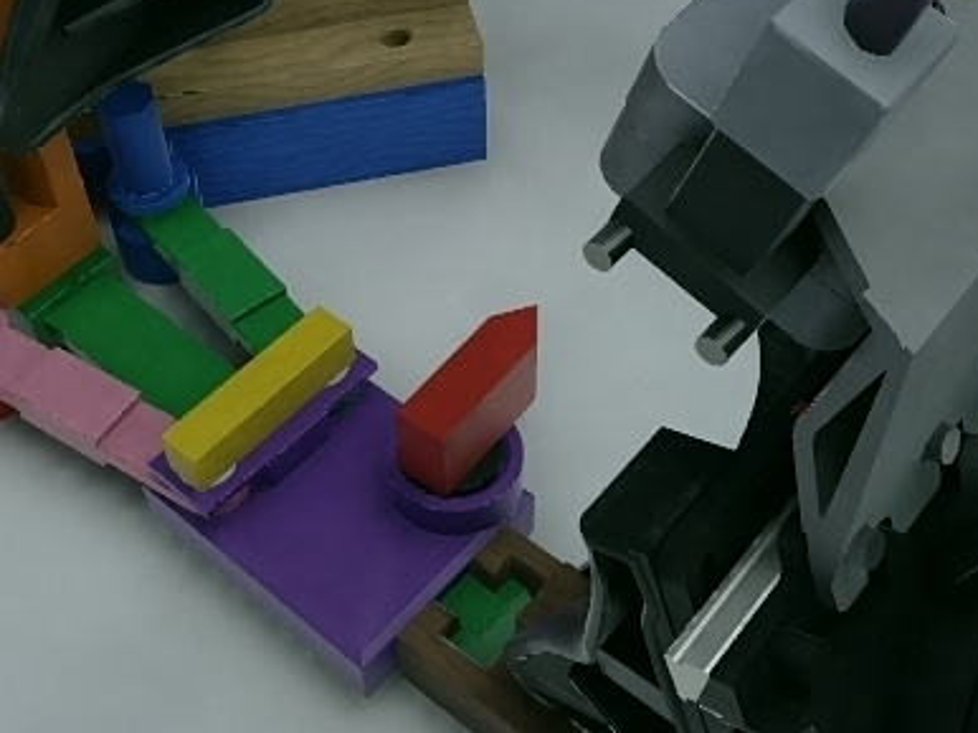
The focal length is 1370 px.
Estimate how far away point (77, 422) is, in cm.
34.8
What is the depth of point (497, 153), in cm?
44.1
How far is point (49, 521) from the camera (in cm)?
36.6
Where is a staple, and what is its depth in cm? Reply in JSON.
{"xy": [295, 353], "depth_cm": 33.8}
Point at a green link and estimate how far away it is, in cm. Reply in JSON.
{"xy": [191, 249], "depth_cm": 38.4}
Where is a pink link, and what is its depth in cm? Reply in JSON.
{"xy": [102, 402], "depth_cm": 35.2}
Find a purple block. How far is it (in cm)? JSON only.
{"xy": [348, 488], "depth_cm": 34.0}
